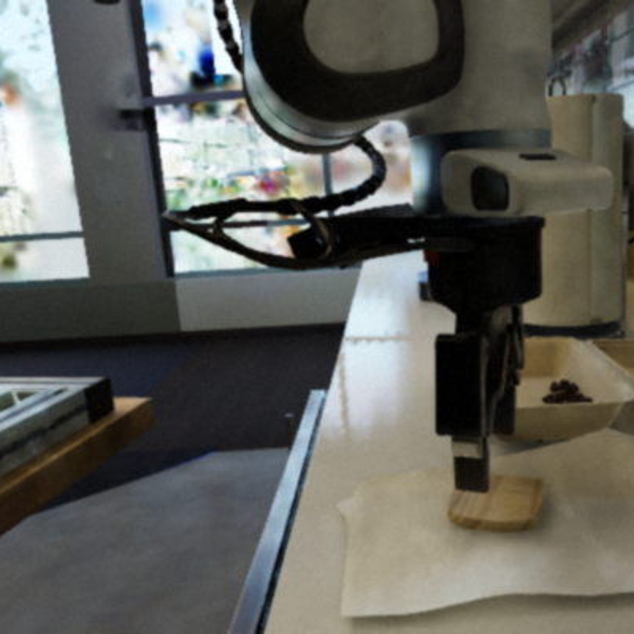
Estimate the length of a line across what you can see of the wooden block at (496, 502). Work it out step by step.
Real span ≈ 6.4 cm
Edge pixels: (450, 499), (543, 507)
Apparent span = √((543 - 450)² + (507 - 499)²) = 93 px
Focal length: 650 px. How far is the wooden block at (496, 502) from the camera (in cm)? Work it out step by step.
Distance = focal length · real span / apparent span = 650 · 6.4 / 93 = 44.7 cm
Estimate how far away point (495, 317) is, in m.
0.403
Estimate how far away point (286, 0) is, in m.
0.317
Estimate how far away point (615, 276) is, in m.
0.819
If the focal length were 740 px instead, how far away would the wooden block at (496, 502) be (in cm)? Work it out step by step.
Distance = focal length · real span / apparent span = 740 · 6.4 / 93 = 50.9 cm
